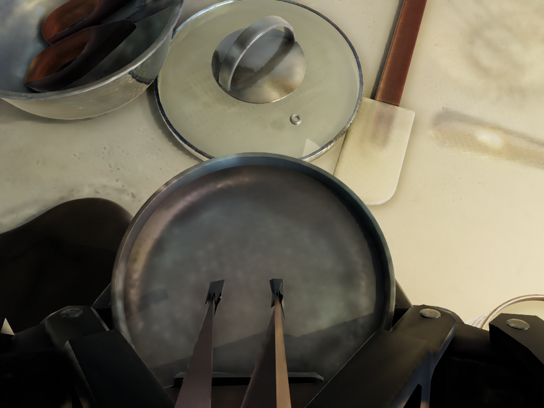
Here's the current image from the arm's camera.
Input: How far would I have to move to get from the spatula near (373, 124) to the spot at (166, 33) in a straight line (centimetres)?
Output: 17.5 cm
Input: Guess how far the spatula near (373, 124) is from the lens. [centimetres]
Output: 40.7 cm
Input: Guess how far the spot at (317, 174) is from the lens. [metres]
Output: 0.144 m
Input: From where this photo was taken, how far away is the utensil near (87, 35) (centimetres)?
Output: 39.6 cm
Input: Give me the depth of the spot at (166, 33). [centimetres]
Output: 35.3 cm
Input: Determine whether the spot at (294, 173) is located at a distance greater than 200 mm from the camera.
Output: no
